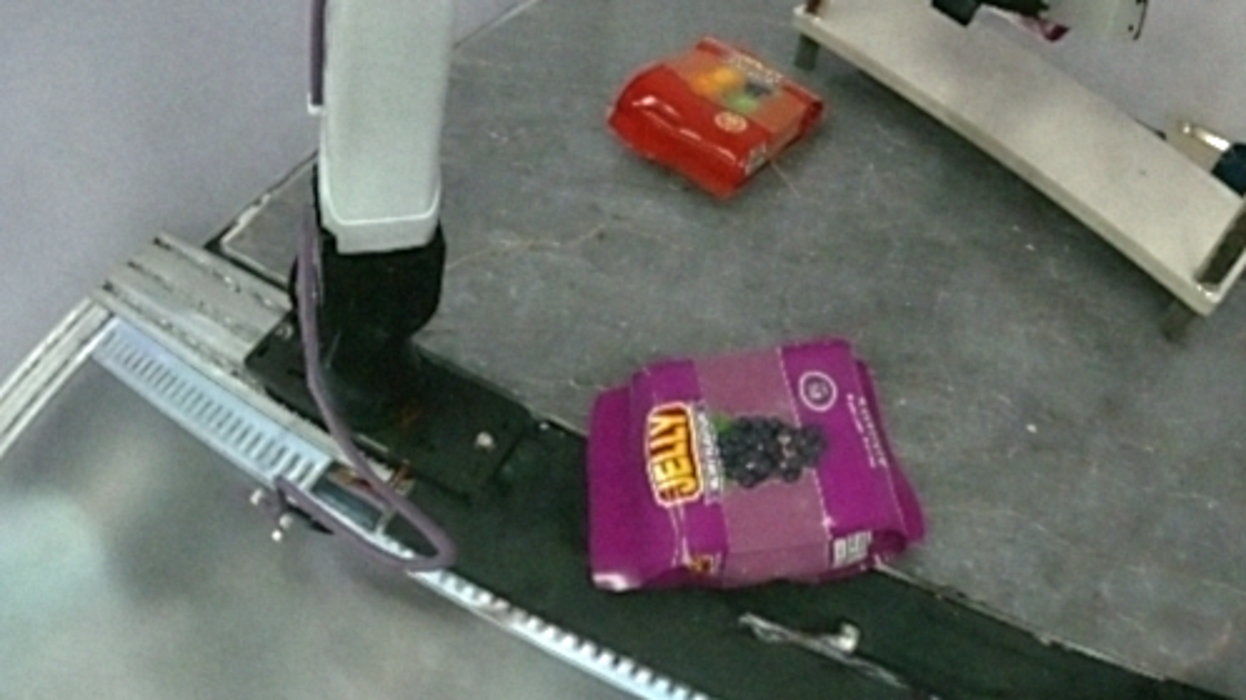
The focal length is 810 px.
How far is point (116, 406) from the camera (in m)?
0.450
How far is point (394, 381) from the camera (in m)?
0.432
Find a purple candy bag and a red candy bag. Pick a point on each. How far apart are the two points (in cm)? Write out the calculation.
Purple candy bag: pixel (831, 496), depth ≈ 43.2 cm
Red candy bag: pixel (739, 106), depth ≈ 67.0 cm
Offset across the image ≈ 29.5 cm
Depth offset = 67.0 − 43.2 = 23.8 cm
Total distance = √(offset across the image² + depth offset²) = √(29.5² + 23.8²) = 37.9 cm
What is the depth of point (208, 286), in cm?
53.3
